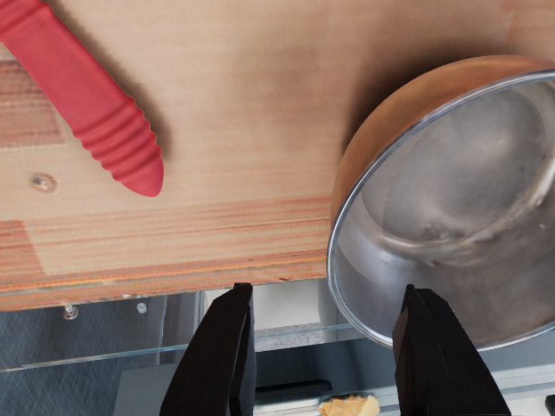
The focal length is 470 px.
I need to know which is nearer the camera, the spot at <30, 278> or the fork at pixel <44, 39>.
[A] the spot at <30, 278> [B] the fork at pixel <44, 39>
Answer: B
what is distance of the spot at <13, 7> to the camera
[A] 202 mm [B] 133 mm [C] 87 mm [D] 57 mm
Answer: B
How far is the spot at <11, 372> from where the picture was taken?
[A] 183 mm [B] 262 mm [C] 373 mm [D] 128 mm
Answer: C
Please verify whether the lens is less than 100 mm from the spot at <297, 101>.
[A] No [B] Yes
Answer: A
